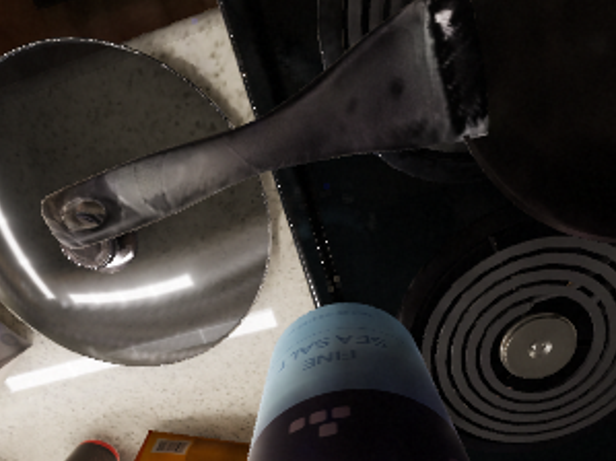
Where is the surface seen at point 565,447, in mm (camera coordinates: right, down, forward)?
(245, 208, 346)

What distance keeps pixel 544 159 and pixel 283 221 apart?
0.195 metres

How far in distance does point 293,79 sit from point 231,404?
299 millimetres

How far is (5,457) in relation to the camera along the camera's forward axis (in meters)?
0.426

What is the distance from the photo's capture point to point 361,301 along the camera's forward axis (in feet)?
1.068

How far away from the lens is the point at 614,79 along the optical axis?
0.281 meters

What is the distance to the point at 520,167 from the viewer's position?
28.3 cm

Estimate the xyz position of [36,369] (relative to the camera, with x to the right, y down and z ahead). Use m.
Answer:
(-0.271, 0.146, 0.402)

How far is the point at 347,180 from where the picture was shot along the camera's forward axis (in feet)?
1.015

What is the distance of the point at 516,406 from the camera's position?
325 mm

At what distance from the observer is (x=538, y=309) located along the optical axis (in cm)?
35.7

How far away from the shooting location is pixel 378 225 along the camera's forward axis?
31.5 cm

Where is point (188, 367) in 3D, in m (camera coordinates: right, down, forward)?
(-0.118, 0.142, 0.395)

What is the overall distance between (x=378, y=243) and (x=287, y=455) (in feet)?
0.734

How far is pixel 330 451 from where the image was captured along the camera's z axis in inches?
3.98
